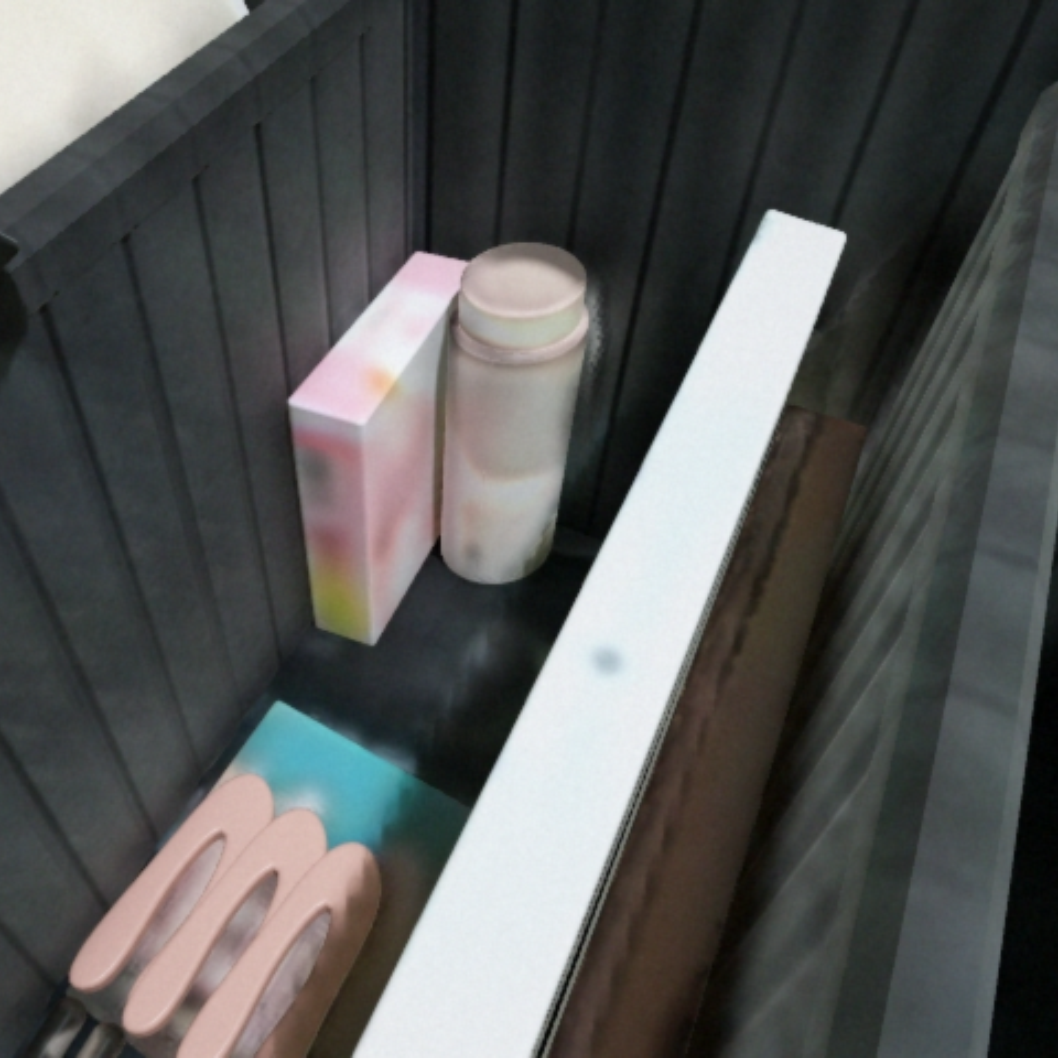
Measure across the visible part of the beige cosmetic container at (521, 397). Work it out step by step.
Actual span ≈ 2.6 cm
Opposite edges: (445, 410), (572, 415)
Span in the image = √((572 − 445)² + (415 − 410)²) = 127 px
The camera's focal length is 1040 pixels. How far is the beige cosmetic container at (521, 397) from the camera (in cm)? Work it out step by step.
Depth = focal length × actual span / span in the image = 1040 × 2.6 / 127 = 21.3 cm
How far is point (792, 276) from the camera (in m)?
0.16
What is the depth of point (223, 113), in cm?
13.9
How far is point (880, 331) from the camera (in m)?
0.19
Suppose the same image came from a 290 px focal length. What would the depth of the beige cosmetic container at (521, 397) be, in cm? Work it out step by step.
Depth = focal length × actual span / span in the image = 290 × 2.6 / 127 = 5.9 cm
